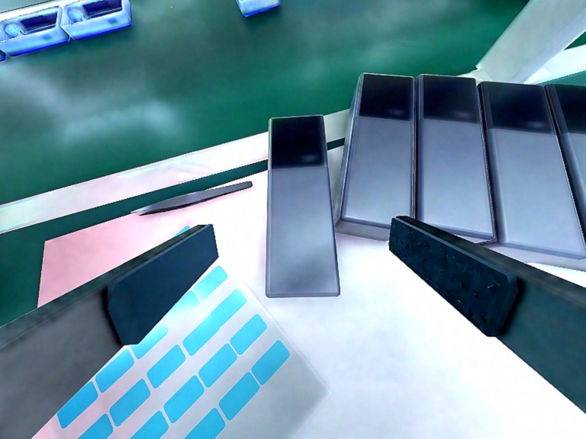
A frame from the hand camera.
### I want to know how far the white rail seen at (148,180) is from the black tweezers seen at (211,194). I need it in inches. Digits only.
3.6

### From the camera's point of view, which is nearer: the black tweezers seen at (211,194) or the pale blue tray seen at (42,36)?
black tweezers

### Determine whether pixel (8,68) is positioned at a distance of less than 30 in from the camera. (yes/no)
Yes.

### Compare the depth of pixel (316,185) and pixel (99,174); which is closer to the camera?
pixel (316,185)

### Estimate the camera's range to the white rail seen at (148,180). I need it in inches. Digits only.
8.2

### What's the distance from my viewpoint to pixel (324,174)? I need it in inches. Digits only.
5.8

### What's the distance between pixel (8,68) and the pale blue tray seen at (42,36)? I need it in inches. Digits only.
3.3

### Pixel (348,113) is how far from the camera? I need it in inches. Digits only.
8.7

